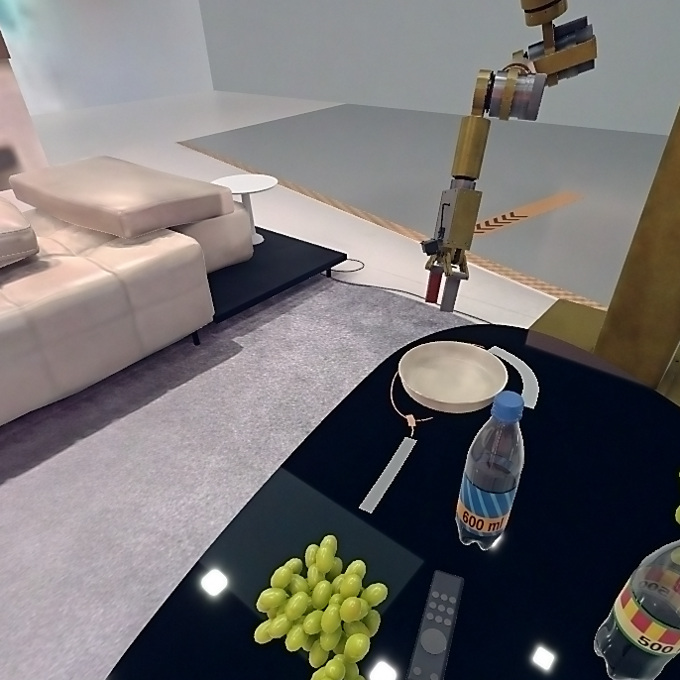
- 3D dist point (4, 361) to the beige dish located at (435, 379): 1091 mm
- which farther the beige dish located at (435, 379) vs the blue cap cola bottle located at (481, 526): the beige dish
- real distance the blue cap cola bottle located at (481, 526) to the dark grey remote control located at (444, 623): 119 mm
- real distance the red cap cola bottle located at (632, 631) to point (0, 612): 1118 mm
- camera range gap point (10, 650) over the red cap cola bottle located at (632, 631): 445 mm
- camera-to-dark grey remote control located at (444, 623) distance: 499 mm
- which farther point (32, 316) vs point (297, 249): point (297, 249)
